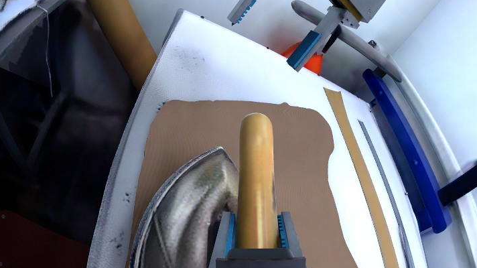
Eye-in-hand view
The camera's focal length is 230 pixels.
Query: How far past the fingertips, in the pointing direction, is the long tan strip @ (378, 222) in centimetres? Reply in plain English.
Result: Ignoring sideways offset, the long tan strip is ahead of the fingertips along the gripper's pointing direction by 25.2 centimetres.
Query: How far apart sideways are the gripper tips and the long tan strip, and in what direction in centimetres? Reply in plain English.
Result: The side offset from the fingertips to the long tan strip works out to 28.7 centimetres to the right.
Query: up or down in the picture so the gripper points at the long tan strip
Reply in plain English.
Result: In my own camera frame, to point at the long tan strip I have to go down.
